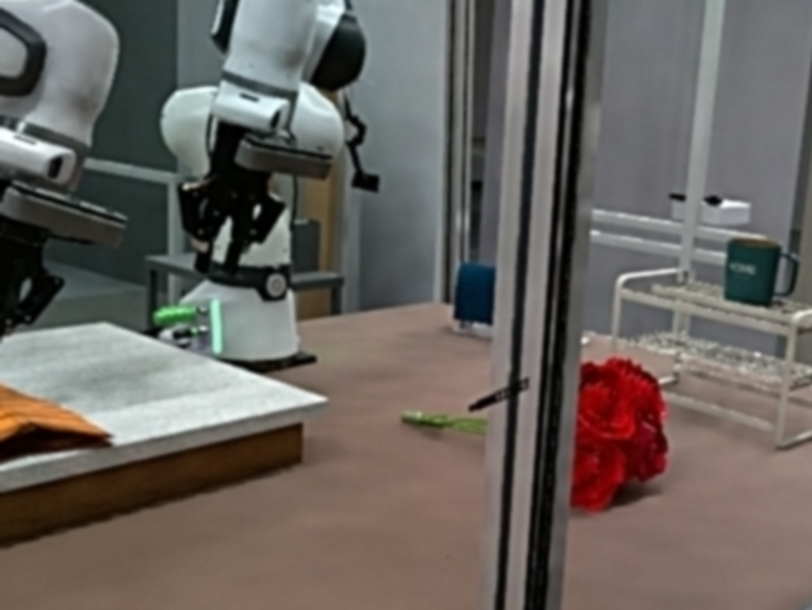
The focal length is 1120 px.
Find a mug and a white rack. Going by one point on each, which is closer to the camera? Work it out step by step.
Mug: at (741, 274), depth ≈ 161.2 cm
White rack: at (685, 288), depth ≈ 179.2 cm
Depths: 161.2 < 179.2
Closer: mug
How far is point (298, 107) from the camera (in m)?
1.622
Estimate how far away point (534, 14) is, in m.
0.636
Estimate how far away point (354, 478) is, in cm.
128.2
